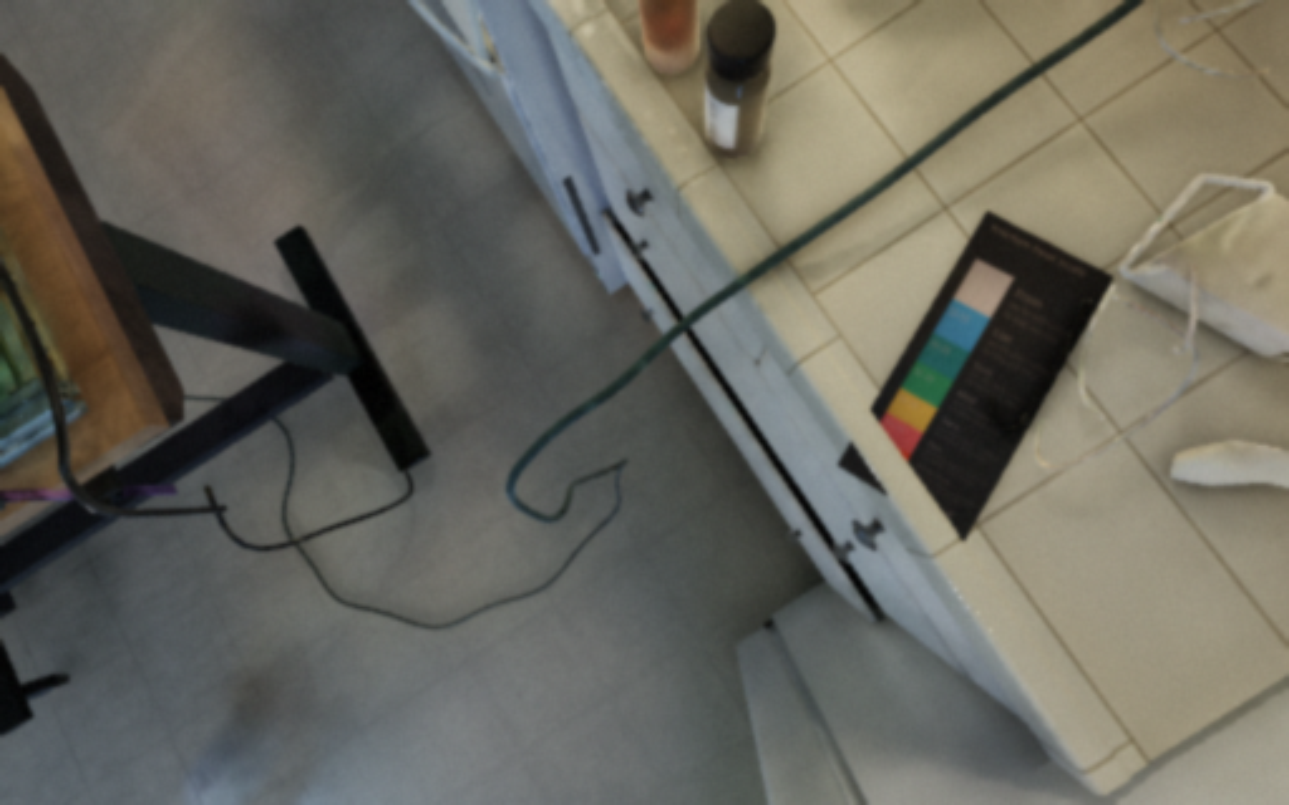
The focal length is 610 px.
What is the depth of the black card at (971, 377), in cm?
42.8
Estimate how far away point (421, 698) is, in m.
1.349
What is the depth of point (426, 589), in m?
1.375
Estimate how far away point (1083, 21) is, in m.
0.443
